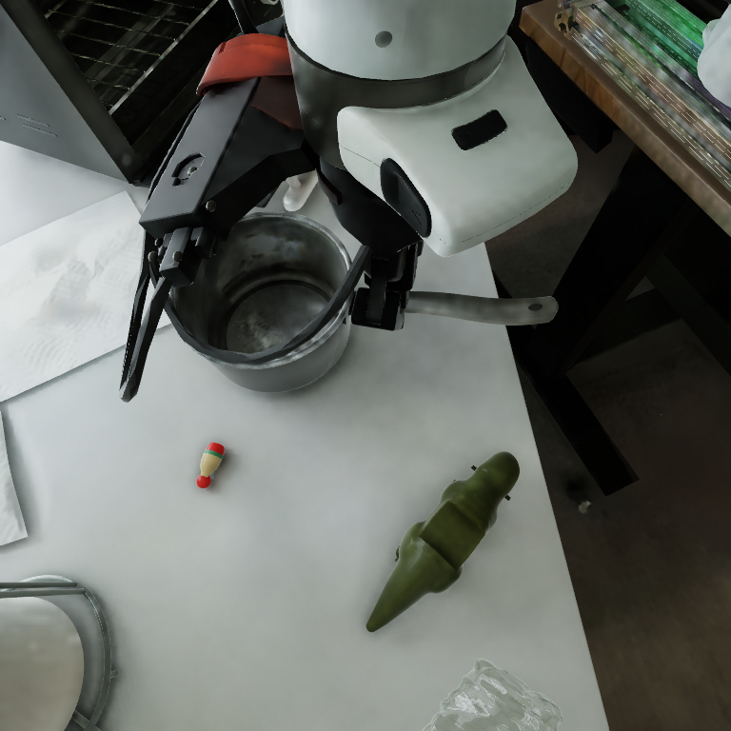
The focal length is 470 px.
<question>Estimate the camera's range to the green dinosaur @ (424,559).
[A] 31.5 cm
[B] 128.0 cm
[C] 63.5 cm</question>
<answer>[A] 31.5 cm</answer>
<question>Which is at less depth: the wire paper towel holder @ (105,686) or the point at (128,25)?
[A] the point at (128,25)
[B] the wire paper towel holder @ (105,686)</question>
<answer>[B] the wire paper towel holder @ (105,686)</answer>
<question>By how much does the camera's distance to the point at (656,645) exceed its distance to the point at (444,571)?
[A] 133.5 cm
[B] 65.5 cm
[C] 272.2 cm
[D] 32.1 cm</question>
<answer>[B] 65.5 cm</answer>
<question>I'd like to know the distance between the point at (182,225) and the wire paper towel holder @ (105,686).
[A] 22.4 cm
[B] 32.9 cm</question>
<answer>[B] 32.9 cm</answer>
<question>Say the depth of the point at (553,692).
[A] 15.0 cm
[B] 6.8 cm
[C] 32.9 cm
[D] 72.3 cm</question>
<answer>[C] 32.9 cm</answer>
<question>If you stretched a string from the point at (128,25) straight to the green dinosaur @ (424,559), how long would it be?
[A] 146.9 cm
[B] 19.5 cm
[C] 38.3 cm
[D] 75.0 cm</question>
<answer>[D] 75.0 cm</answer>
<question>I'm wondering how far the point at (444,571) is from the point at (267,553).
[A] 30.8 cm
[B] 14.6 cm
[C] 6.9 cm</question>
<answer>[B] 14.6 cm</answer>
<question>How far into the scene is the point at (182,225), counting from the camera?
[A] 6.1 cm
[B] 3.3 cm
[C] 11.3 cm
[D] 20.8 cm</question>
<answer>[D] 20.8 cm</answer>
